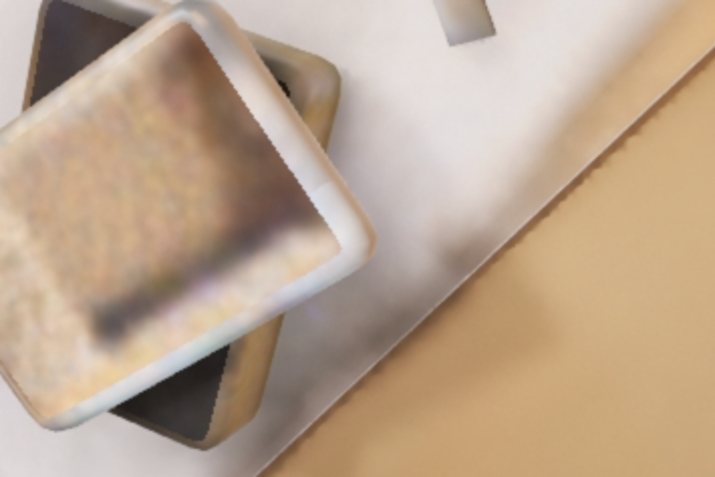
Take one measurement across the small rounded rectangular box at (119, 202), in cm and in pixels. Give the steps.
Actual span ~ 5.6 cm
Edges: (46, 95), (218, 347)
Span in the image = sqrt((218 - 46)**2 + (347 - 95)**2) = 305 px
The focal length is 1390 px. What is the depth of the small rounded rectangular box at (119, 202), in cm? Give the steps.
Distance = focal length * actual span / span in the image = 1390 * 5.6 / 305 = 25.5 cm
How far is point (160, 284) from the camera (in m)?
0.256
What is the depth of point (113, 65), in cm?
24.9
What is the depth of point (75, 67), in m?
0.263
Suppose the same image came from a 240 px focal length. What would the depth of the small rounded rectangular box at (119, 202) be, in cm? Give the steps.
Distance = focal length * actual span / span in the image = 240 * 5.6 / 305 = 4.4 cm
